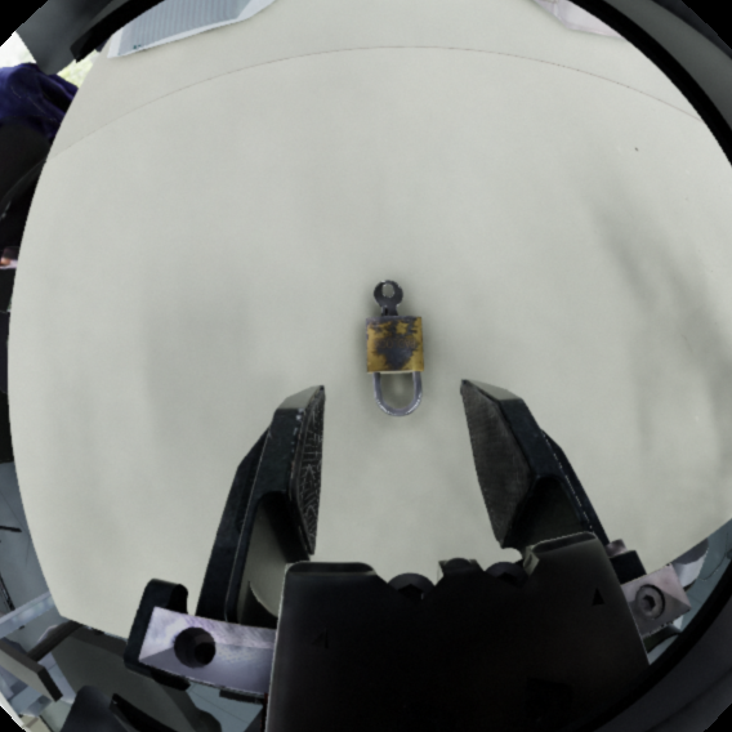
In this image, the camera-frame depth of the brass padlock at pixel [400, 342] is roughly 14.2 cm.
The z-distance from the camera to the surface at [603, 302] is 15.6 cm.
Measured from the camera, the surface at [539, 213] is 16.1 cm away.
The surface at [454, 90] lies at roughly 17.1 cm from the camera.
